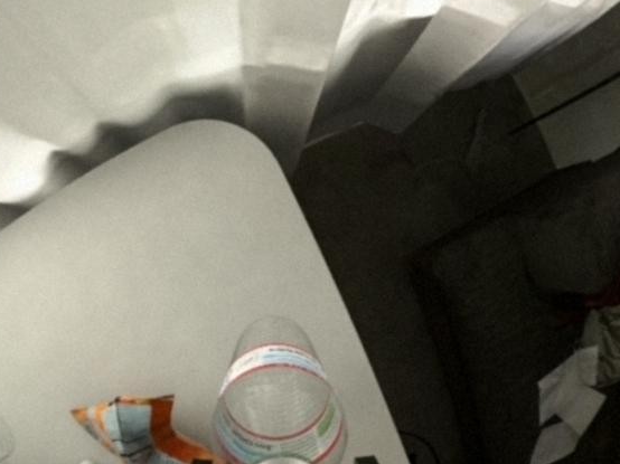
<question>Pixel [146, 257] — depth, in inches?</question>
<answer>10.4 inches</answer>
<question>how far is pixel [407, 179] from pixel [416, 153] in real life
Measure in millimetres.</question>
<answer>106 millimetres</answer>
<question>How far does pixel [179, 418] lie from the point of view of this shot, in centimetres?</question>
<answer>25.5 centimetres</answer>
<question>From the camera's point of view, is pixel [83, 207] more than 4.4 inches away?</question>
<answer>Yep</answer>
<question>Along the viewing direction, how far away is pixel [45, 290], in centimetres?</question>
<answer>24.6 centimetres</answer>
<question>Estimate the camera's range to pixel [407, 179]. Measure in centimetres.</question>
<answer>109.9 centimetres</answer>
